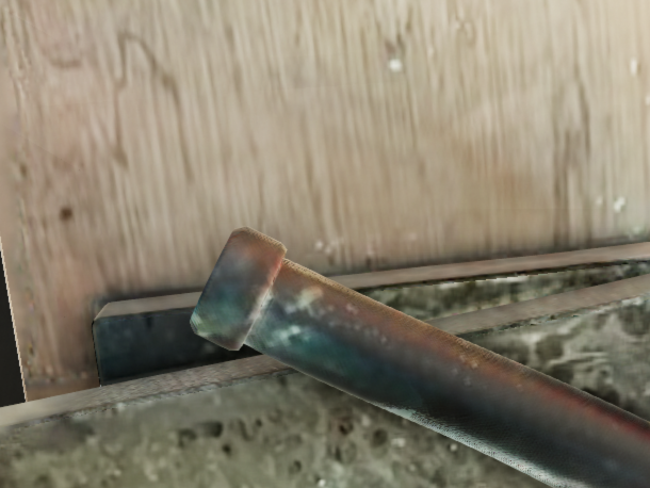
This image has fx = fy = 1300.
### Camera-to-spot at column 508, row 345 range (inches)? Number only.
11.0

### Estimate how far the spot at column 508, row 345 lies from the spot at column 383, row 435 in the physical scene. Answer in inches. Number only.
1.3

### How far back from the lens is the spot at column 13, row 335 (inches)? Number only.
33.4

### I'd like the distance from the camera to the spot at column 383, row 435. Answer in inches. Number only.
11.1

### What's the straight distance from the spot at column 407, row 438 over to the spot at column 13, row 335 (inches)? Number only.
23.9

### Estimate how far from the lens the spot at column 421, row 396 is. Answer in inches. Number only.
10.3

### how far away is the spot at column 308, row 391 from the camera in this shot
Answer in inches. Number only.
11.1

